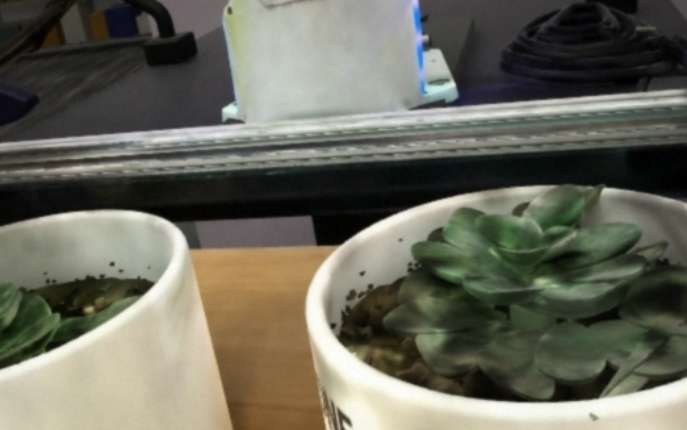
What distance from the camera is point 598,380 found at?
0.128 metres

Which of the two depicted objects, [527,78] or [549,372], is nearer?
[549,372]

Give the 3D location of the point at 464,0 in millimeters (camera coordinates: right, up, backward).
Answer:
(164, 290, -1063)

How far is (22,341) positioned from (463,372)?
9.6cm

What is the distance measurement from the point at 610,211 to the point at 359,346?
0.062 meters

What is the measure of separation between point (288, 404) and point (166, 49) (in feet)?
2.626

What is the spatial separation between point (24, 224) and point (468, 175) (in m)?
0.338

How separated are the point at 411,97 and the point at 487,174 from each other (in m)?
0.096

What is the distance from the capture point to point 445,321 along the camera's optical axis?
13.8 cm

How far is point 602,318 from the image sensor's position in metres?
0.144

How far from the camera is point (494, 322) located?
5.43 inches

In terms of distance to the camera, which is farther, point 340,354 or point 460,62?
point 460,62

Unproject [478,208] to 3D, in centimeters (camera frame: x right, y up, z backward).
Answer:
(3.0, 0.1, -17.4)

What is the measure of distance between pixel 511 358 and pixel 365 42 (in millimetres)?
433

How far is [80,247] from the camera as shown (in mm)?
204

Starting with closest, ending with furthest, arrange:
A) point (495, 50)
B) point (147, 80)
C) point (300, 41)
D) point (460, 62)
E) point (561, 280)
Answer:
point (561, 280), point (300, 41), point (460, 62), point (495, 50), point (147, 80)

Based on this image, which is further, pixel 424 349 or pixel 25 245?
pixel 25 245

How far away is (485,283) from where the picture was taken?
13.6 cm

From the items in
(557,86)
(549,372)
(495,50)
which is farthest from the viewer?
(495,50)

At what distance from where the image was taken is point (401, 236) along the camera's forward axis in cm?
16.9

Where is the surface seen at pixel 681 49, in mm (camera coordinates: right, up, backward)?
(241, 118, -564)

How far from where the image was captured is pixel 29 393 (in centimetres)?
13.5

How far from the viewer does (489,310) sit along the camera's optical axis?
14.2 cm
